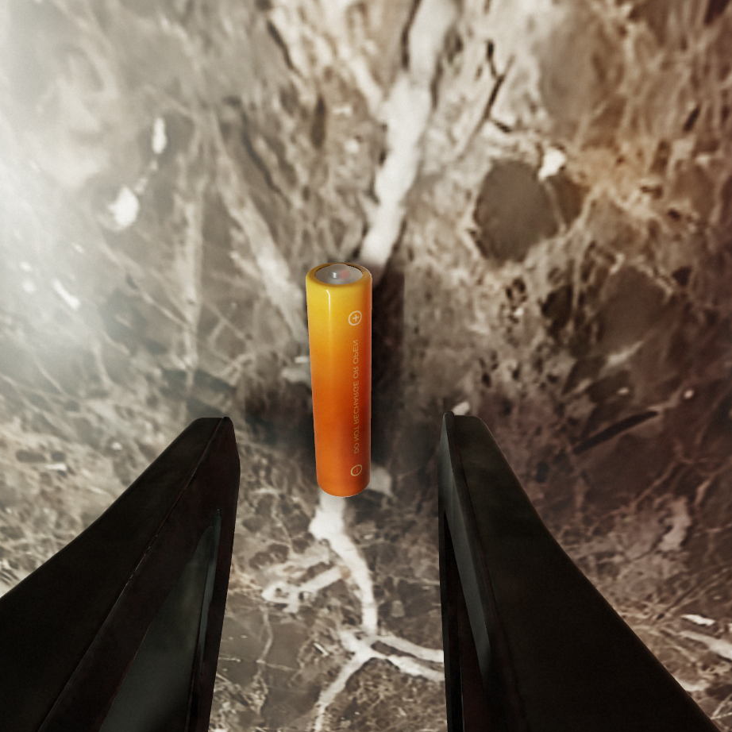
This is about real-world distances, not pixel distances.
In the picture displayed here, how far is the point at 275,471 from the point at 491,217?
6.5 centimetres

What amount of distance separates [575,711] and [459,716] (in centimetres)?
4.3

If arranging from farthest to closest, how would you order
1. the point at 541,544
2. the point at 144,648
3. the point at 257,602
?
1. the point at 257,602
2. the point at 144,648
3. the point at 541,544

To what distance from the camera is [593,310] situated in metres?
0.104

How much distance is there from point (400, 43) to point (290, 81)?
1.6cm

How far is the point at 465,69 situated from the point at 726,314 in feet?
0.198

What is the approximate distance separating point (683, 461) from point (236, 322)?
9.0cm

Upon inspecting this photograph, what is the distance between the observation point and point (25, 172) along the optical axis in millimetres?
93

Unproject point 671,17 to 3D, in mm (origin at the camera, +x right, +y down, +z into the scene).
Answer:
(40, -46, 80)

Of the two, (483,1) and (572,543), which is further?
(572,543)

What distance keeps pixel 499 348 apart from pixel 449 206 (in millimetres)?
28

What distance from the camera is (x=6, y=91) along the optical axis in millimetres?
87

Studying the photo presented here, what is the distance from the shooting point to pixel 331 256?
0.099 m

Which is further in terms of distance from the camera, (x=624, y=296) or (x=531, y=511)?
(x=624, y=296)

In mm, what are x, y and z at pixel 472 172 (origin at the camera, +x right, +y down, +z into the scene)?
(16, -29, 92)

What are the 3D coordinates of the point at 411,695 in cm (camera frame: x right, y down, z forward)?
(1.2, 9.0, 16.8)

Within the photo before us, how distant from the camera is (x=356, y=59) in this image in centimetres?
8.4

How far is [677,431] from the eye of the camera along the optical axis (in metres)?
0.118

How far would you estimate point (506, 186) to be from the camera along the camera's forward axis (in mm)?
93

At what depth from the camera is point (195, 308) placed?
105 mm

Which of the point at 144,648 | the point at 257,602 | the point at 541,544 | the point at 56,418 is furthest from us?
the point at 257,602

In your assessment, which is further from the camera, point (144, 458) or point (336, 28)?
point (144, 458)

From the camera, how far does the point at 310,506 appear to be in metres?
0.130
